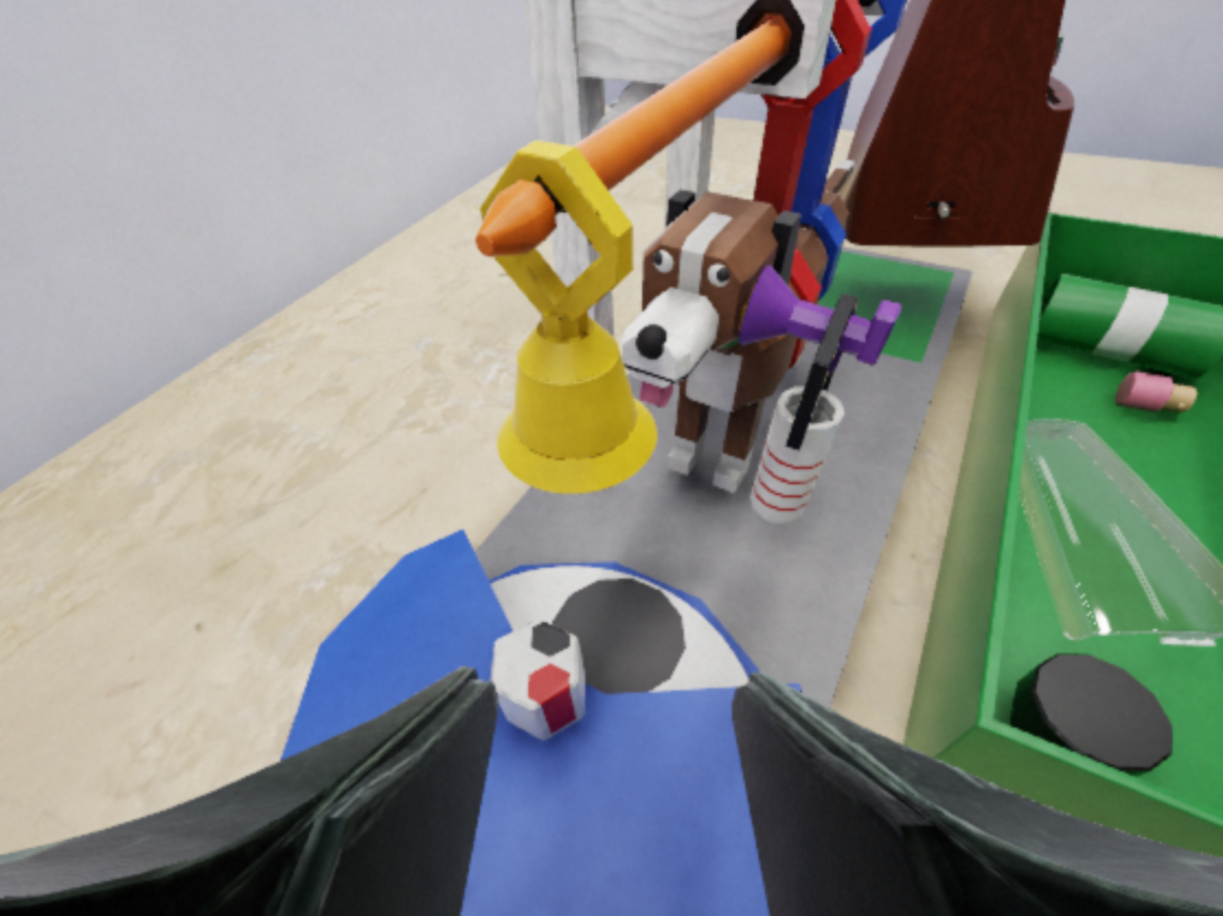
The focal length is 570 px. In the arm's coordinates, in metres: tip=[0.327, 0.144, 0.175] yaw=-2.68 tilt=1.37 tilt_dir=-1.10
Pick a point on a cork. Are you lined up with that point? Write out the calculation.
Cork: pixel (1171, 397)
Going straight down, the gripper lands at: (622, 782)
Offset right in the picture: about 0.314 m
Offset up in the picture: about 0.211 m
Picture right, in the arm's axes = (cos(yaw), sin(yaw)) = (cos(-2.68), sin(-2.68)) = (-0.895, -0.445)
Picture up, in the arm's axes = (-sin(yaw), cos(yaw)) = (0.445, -0.895)
Move = offset right * picture right + offset up * picture up = 0.314 * (-0.895, -0.445) + 0.211 * (0.445, -0.895) = (-0.187, -0.329) m
Target = tip + move = (0.327, 0.144) + (-0.187, -0.329) = (0.140, -0.185) m
Distance to move = sqrt((-0.187)^2 + (-0.329)^2) = 0.378 m
Lined up (within 0.02 m)? 0.378 >= 0.02, so no
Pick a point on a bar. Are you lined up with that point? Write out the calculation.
Bar: pixel (641, 141)
Going straight down, the gripper lands at: (622, 782)
Offset right in the picture: about 0.009 m
Offset up in the picture: about 0.077 m
Picture right, in the arm's axes = (cos(yaw), sin(yaw)) = (cos(-2.68), sin(-2.68)) = (-0.895, -0.445)
Picture up, in the arm's axes = (-sin(yaw), cos(yaw)) = (0.445, -0.895)
Move = offset right * picture right + offset up * picture up = 0.009 * (-0.895, -0.445) + 0.077 * (0.445, -0.895) = (0.026, -0.073) m
Target = tip + move = (0.327, 0.144) + (0.026, -0.073) = (0.353, 0.071) m
Distance to move = sqrt(0.026^2 + (-0.073)^2) = 0.077 m
Lined up (within 0.02 m)? 0.077 >= 0.02, so no
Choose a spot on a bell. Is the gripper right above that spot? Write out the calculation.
Bell: pixel (573, 369)
Going straight down, the gripper lands at: (622, 782)
Offset right in the picture: about -0.006 m
Offset up in the picture: about 0.049 m
Picture right, in the arm's axes = (cos(yaw), sin(yaw)) = (cos(-2.68), sin(-2.68)) = (-0.895, -0.445)
Picture up, in the arm's axes = (-sin(yaw), cos(yaw)) = (0.445, -0.895)
Move = offset right * picture right + offset up * picture up = -0.006 * (-0.895, -0.445) + 0.049 * (0.445, -0.895) = (0.027, -0.041) m
Target = tip + move = (0.327, 0.144) + (0.027, -0.041) = (0.354, 0.103) m
Distance to move = sqrt(0.027^2 + (-0.041)^2) = 0.049 m
Lined up (within 0.02 m)? 0.049 >= 0.02, so no
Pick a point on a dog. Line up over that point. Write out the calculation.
Dog: pixel (713, 296)
Going straight down, the gripper lands at: (622, 782)
Offset right in the picture: about 0.032 m
Offset up in the picture: about 0.115 m
Picture right, in the arm's axes = (cos(yaw), sin(yaw)) = (cos(-2.68), sin(-2.68)) = (-0.895, -0.445)
Picture up, in the arm's axes = (-sin(yaw), cos(yaw)) = (0.445, -0.895)
Move = offset right * picture right + offset up * picture up = 0.032 * (-0.895, -0.445) + 0.115 * (0.445, -0.895) = (0.023, -0.117) m
Target = tip + move = (0.327, 0.144) + (0.023, -0.117) = (0.350, 0.027) m
Distance to move = sqrt(0.023^2 + (-0.117)^2) = 0.119 m
Lined up before the move (within 0.02 m)? 0.119 >= 0.02, so no
